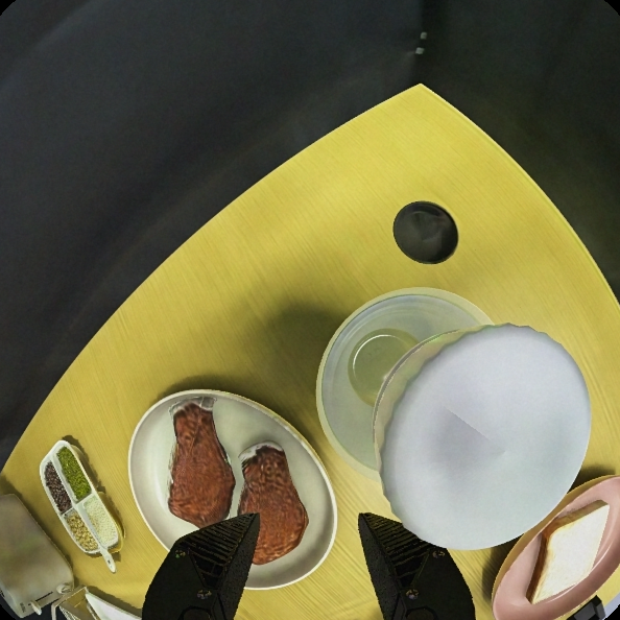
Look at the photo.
Along the camera's viewing axis, the white divided tray @ (75,452) is 26.3 centimeters out.
The camera sees the bread slice @ (559,528) at a depth of 15.4 centimeters.
The distance from the camera to the point at (114,522) is 24.0 centimeters.
The straight-line distance between the bread slice @ (559,528) and the white divided tray @ (75,452) is 55.7 centimeters.
